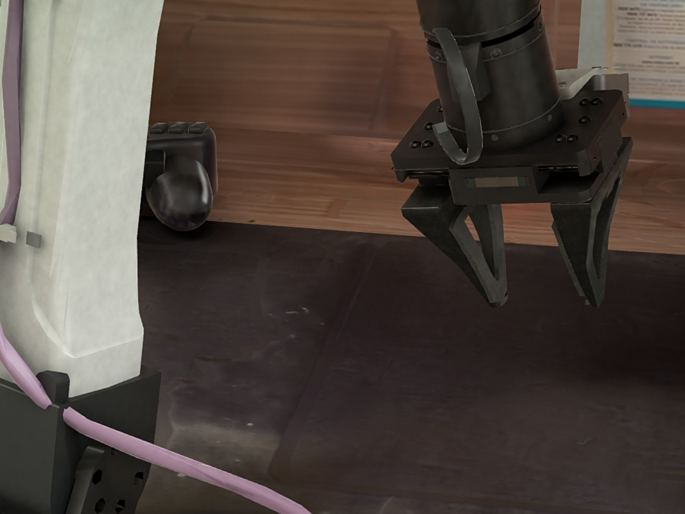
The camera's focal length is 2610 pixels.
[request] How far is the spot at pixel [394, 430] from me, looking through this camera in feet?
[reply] 4.3 ft
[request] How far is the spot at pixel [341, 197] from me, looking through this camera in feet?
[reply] 5.1 ft
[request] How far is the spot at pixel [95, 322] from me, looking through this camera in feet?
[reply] 3.3 ft
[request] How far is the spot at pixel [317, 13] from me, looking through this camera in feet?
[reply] 5.2 ft
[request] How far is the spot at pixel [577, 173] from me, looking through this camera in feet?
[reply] 4.1 ft
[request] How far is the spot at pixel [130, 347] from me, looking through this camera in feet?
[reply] 3.4 ft
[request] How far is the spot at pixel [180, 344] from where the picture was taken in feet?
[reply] 4.6 ft
